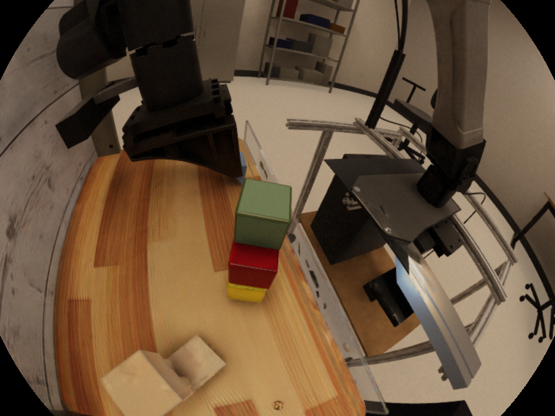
Q: Say which is more distant from the camera: the yellow block at (234, 292) or the green block at (256, 198). Tell me briefly.
A: The more distant is the yellow block.
Q: Say which is more distant from the camera: the red arch at (246, 269) or the surface at (330, 349). Tell me briefly.
A: The more distant is the surface at (330, 349).
Q: Say which is more distant from the camera: the wooden cube block at (136, 396) or the surface at (246, 266). Tell me briefly.
A: The more distant is the surface at (246, 266).
Q: Say which is more distant from the camera: the surface at (64, 140) or the surface at (143, 237). Tell me briefly.
A: The more distant is the surface at (143, 237).
Q: Say which is more distant from the camera: the surface at (356, 253) or the surface at (475, 200). Tell me briefly.
A: The more distant is the surface at (356, 253).
Q: distance from camera to the surface at (139, 61)? Tell me briefly.
A: Roughly 10.4 cm from the viewpoint.
Q: What distance is there between the green block at (256, 198) and the yellow block at (234, 292)? Tell me briefly.
A: Roughly 7.5 cm.
Q: how far is the wooden cube block at (136, 396) from the red arch at (246, 269) in real life
Tell me briefly.
A: About 9.2 cm, straight-line.
